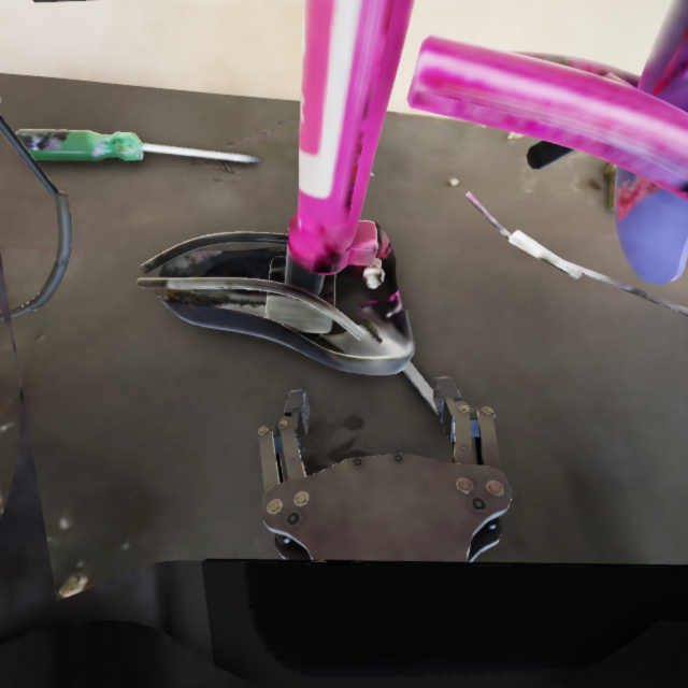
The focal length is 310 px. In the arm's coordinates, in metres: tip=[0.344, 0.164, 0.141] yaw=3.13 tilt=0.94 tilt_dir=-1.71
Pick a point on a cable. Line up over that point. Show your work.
Cable: pixel (66, 220)
Where the gripper would land: (359, 404)
Error right in the picture: about -0.142 m
Error up in the picture: about 0.075 m
Picture right, in the arm's axes = (cos(yaw), sin(yaw)) = (cos(3.13), sin(3.13)) = (-1.000, 0.012)
Picture up, in the arm's axes = (-sin(yaw), cos(yaw)) = (-0.012, -1.000)
Move = error right * picture right + error up * picture up = -0.142 * (-1.000, 0.012) + 0.075 * (-0.012, -1.000) = (0.141, -0.077) m
Goal = tip + move = (0.344, 0.164) + (0.141, -0.077) = (0.485, 0.087) m
Length of the move = sqrt(0.141^2 + (-0.077)^2) = 0.161 m
Lined up before the move (within 0.02 m)? 0.161 >= 0.02, so no
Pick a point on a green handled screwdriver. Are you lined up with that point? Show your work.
Green handled screwdriver: pixel (94, 145)
Where the gripper would land: (359, 404)
Error right in the picture: about -0.203 m
Error up in the picture: about 0.221 m
Picture right, in the arm's axes = (cos(yaw), sin(yaw)) = (cos(3.13), sin(3.13)) = (-1.000, 0.012)
Picture up, in the arm's axes = (-sin(yaw), cos(yaw)) = (-0.012, -1.000)
Move = error right * picture right + error up * picture up = -0.203 * (-1.000, 0.012) + 0.221 * (-0.012, -1.000) = (0.200, -0.223) m
Goal = tip + move = (0.344, 0.164) + (0.200, -0.223) = (0.544, -0.059) m
Length of the move = sqrt(0.200^2 + (-0.223)^2) = 0.300 m
Lined up (within 0.02 m)? 0.300 >= 0.02, so no
